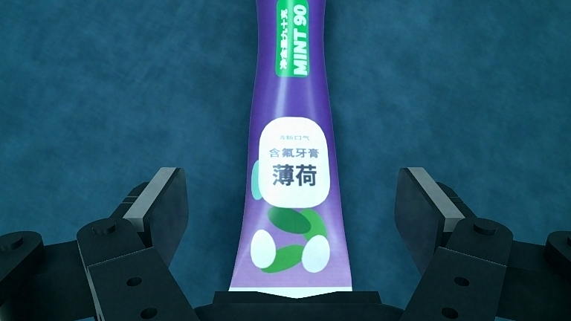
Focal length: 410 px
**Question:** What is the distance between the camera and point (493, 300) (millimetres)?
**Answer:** 65 mm

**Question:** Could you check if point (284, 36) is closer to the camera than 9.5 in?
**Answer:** yes

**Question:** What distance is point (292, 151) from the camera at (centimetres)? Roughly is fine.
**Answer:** 16 cm

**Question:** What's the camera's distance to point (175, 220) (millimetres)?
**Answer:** 127 mm

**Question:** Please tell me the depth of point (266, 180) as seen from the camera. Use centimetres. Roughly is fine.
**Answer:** 16 cm

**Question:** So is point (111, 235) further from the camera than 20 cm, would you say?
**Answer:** no

